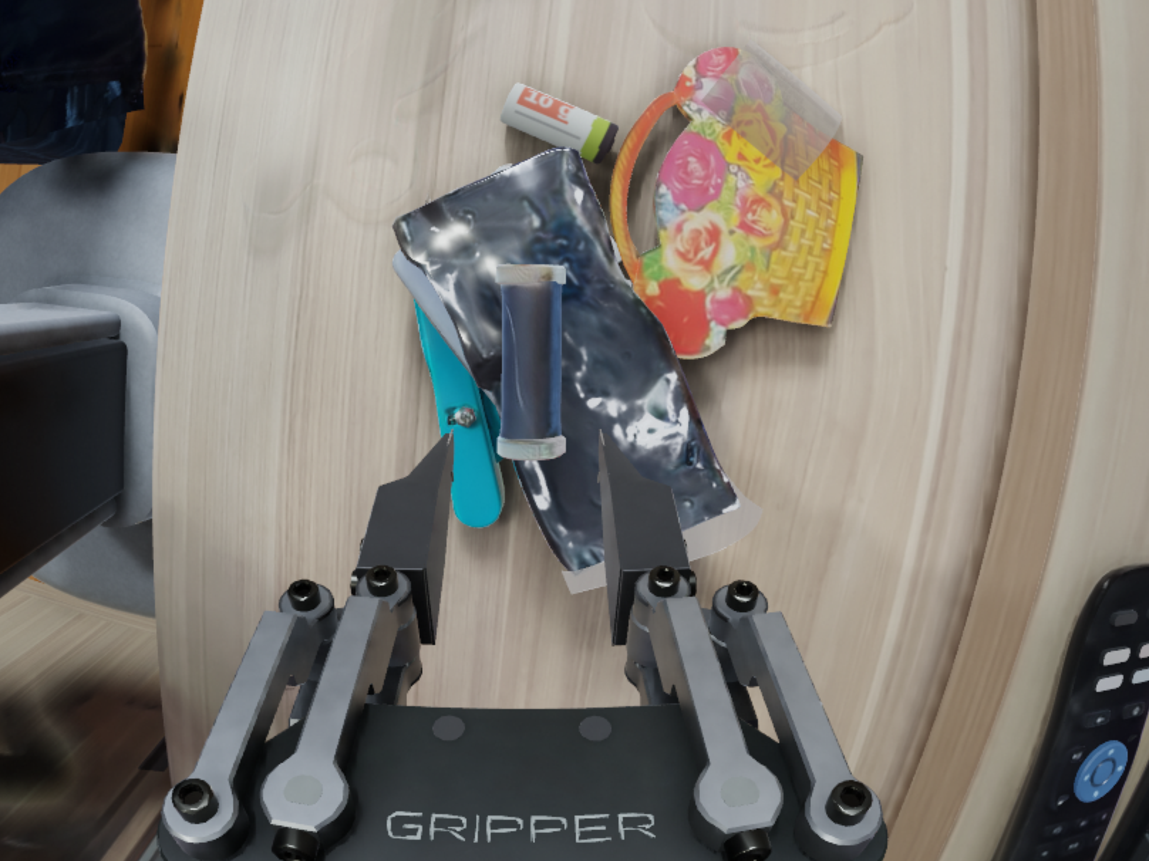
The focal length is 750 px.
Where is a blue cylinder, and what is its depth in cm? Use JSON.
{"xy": [535, 419], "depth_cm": 21.3}
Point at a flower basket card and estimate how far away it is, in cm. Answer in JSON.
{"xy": [731, 273], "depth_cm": 25.4}
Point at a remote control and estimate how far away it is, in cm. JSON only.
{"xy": [1080, 783], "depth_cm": 17.0}
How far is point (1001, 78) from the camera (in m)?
0.26
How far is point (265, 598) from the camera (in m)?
0.28
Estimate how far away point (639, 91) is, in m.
0.26
